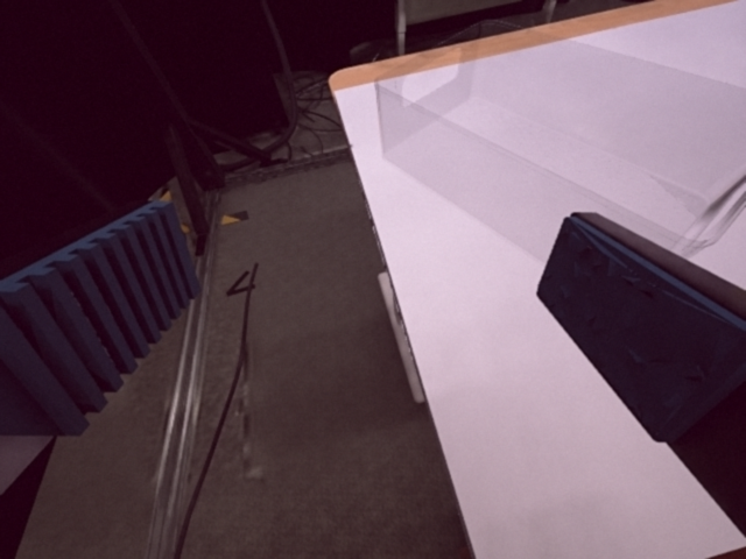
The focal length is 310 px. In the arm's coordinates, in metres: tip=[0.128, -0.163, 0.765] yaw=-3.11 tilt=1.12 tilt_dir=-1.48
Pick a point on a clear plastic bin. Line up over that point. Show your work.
Clear plastic bin: at (664, 176)
Where the gripper would land: (403, 448)
Gap right in the picture ≈ 0.242 m
Gap up in the picture ≈ 0.172 m
Picture right, in the arm's axes = (cos(yaw), sin(yaw)) = (cos(-3.11), sin(-3.11)) = (-1.000, -0.032)
Picture up, in the arm's axes = (-sin(yaw), cos(yaw)) = (0.032, -1.000)
Move = gap right * picture right + gap up * picture up = 0.242 * (-1.000, -0.032) + 0.172 * (0.032, -1.000) = (-0.236, -0.180) m
New position = tip + move = (0.128, -0.163) + (-0.236, -0.180) = (-0.108, -0.343) m
Length of the move = sqrt((-0.236)^2 + (-0.180)^2) = 0.297 m
Lined up before the move (within 0.02 m)? 0.297 >= 0.02, so no
